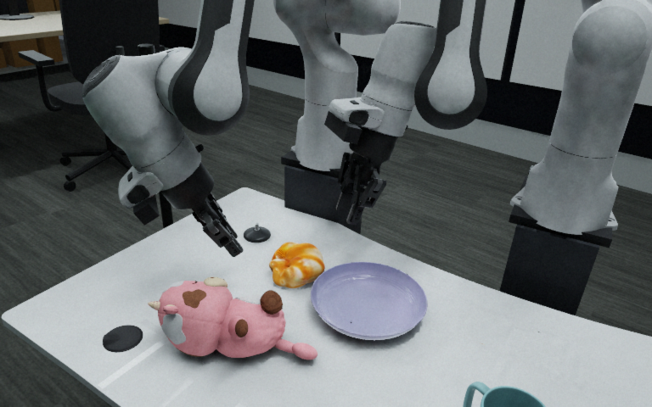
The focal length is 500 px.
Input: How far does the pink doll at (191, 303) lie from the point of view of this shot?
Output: Looks like 69.7 centimetres.
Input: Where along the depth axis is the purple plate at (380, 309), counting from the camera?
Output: The purple plate at (380, 309) sits about 84.6 centimetres away.
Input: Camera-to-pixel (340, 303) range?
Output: 85.5 centimetres, roughly.
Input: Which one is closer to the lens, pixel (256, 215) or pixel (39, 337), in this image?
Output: Pixel (39, 337) is nearer.
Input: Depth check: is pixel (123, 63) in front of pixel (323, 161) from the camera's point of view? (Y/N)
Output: Y.
